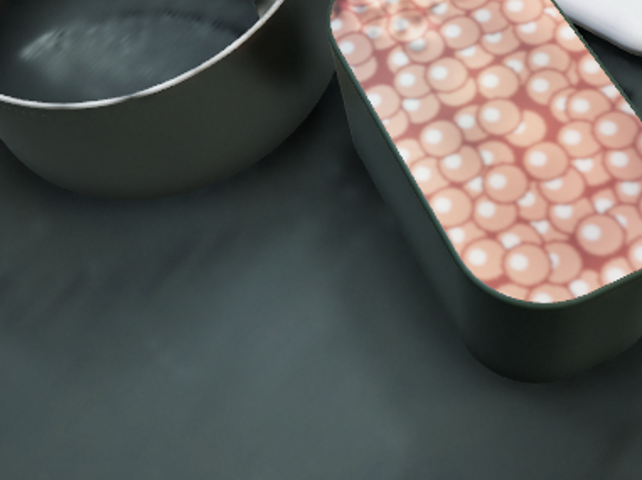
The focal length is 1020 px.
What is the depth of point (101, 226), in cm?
18.5
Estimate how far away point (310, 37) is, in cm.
17.4
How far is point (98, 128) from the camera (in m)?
0.163
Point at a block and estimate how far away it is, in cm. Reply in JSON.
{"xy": [513, 103], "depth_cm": 14.2}
